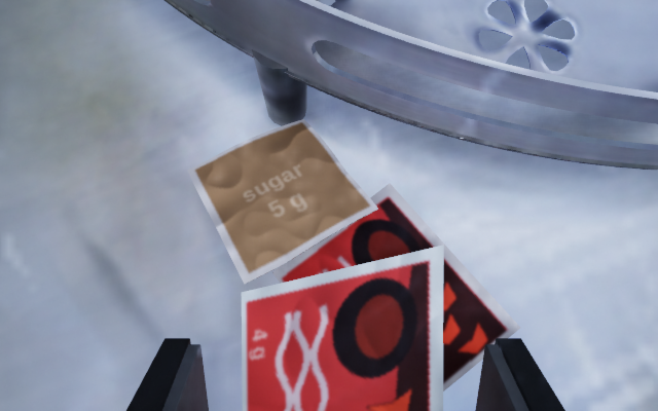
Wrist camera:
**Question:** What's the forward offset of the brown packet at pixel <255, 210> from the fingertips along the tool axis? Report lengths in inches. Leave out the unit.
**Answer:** 1.5

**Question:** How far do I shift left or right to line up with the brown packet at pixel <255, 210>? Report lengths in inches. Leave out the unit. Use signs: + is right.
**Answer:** -1.0

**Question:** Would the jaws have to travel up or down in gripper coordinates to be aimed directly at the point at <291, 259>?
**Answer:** up

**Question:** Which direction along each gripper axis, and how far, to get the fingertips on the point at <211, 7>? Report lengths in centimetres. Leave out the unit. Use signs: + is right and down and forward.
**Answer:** (-3.5, -9.4, 3.6)

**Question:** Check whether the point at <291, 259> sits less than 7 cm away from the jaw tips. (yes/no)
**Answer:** Yes.

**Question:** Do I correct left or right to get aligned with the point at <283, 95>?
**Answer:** left

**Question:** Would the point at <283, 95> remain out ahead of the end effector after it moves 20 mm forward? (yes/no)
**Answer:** Yes.

